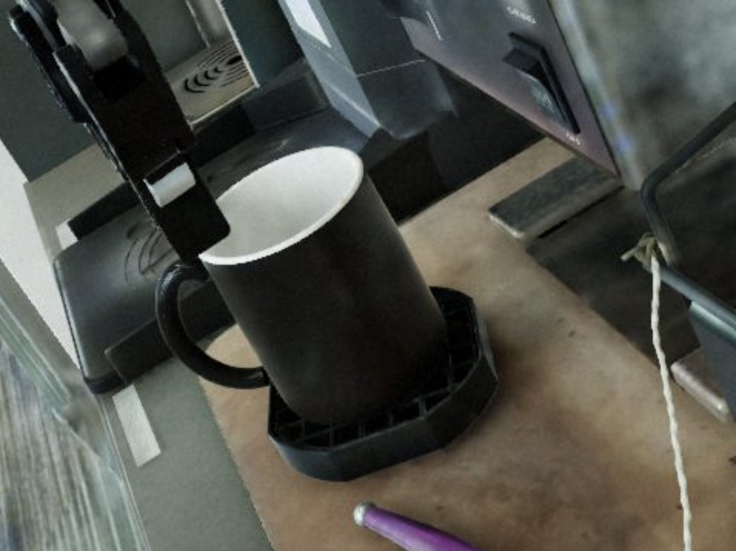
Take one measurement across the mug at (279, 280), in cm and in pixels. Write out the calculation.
True size ≈ 12.0 cm
Edge pixels: (229, 188), (356, 421)
Apparent size = √((356 − 229)² + (421 − 188)²) = 265 px
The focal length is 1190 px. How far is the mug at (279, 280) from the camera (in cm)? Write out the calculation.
Distance from the camera = focal length × true size / apparent size = 1190 × 12.0 / 265 = 53.9 cm
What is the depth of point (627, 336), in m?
0.509
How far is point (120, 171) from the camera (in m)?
0.418
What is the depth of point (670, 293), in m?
0.517
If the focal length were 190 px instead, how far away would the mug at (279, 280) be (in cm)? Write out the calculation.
Distance from the camera = focal length × true size / apparent size = 190 × 12.0 / 265 = 8.6 cm
